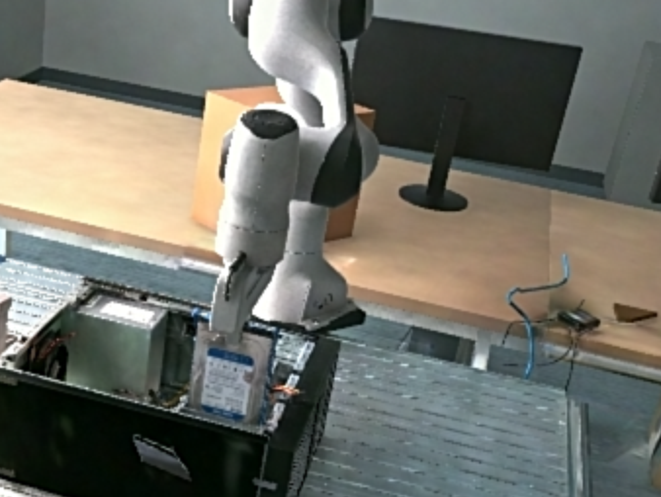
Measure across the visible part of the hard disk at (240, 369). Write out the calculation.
True size: about 10.7 cm
Edge pixels: (193, 359), (271, 376)
Size in pixels = sqrt((271 - 193)^2 + (376 - 359)^2) = 80 px
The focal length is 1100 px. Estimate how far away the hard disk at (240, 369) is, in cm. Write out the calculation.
Distance = focal length * true size / size in pixels = 1100 * 10.7 / 80 = 147.1 cm
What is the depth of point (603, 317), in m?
2.553
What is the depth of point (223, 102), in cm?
263.6
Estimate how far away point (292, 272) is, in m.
2.036
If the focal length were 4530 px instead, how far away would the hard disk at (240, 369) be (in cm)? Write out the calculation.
Distance = focal length * true size / size in pixels = 4530 * 10.7 / 80 = 605.9 cm
